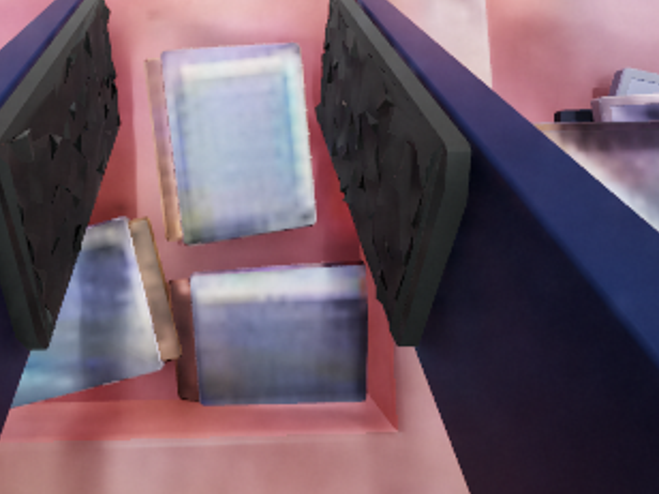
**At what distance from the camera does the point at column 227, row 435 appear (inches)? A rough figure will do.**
~4 inches

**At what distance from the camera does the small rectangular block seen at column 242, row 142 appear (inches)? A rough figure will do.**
~4 inches

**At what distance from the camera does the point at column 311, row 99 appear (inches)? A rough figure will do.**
~4 inches

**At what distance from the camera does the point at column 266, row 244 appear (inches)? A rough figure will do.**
~4 inches

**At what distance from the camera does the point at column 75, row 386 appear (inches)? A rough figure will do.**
~4 inches

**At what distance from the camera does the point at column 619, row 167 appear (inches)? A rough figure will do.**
~4 inches

